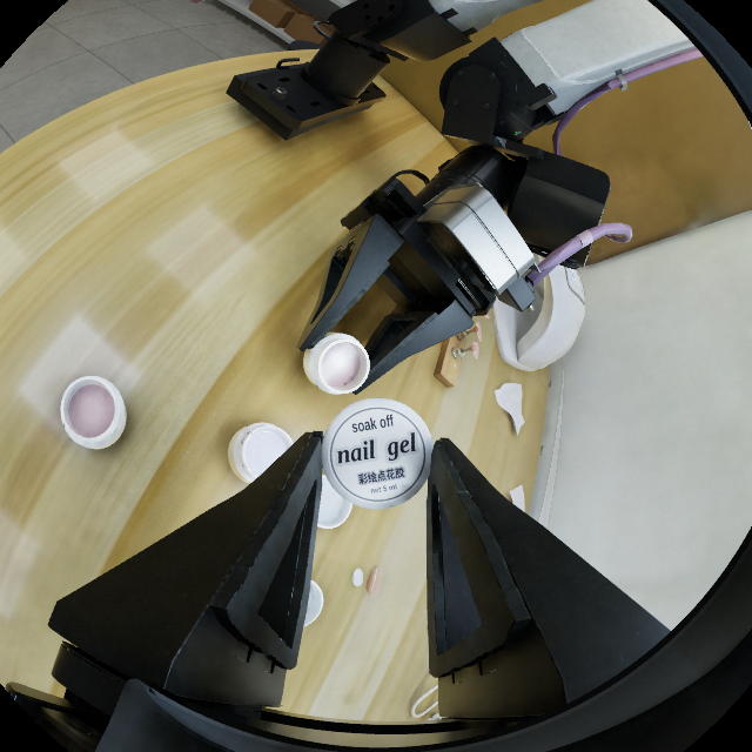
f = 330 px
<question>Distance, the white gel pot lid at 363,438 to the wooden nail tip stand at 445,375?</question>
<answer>20.1 cm.</answer>
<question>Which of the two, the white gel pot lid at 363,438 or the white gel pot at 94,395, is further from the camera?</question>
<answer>The white gel pot.</answer>
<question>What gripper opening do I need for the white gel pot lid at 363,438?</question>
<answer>3.2 cm.</answer>
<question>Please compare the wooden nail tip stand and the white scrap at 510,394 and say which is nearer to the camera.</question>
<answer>The wooden nail tip stand.</answer>
